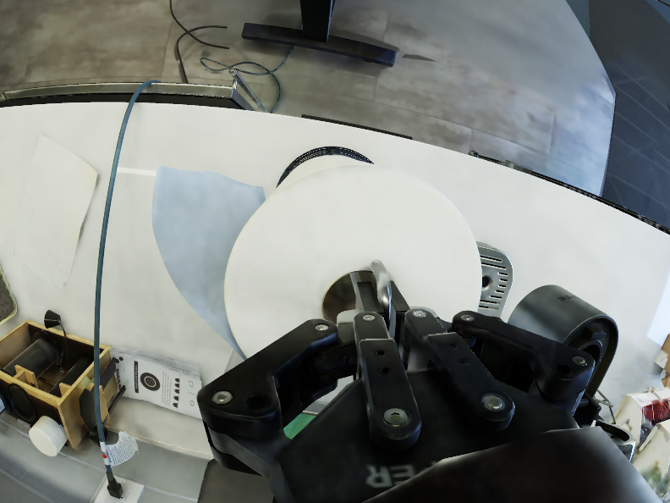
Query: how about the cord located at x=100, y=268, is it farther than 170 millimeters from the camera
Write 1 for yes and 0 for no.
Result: 1
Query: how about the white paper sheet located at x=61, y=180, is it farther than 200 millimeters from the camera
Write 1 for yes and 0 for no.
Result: 1
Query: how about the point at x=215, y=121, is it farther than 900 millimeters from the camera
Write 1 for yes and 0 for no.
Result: 0
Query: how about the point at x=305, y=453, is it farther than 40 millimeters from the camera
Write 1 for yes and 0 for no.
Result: 1
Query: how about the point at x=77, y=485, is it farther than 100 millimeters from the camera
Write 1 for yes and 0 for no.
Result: 1
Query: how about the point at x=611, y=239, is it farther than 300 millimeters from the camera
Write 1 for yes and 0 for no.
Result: 1
